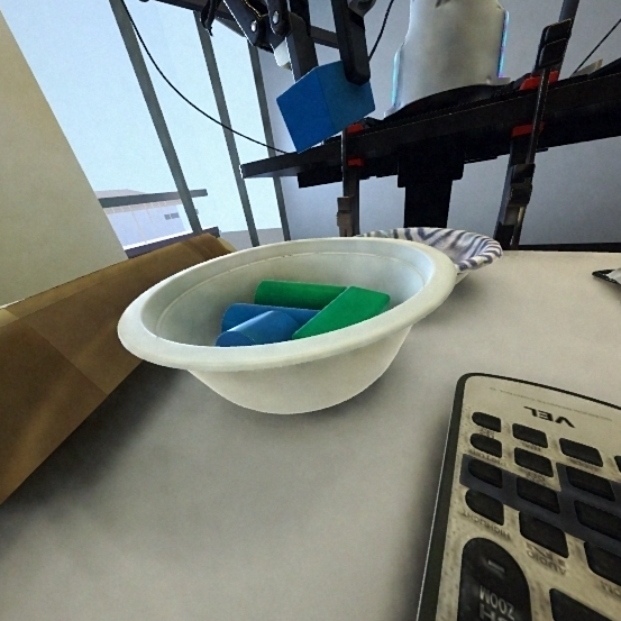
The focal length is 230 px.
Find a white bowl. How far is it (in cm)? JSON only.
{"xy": [416, 270], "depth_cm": 12.4}
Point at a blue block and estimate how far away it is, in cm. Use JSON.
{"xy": [334, 100], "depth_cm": 12.7}
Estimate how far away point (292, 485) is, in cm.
8.8
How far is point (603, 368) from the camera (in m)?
0.11
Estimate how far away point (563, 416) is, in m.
0.07
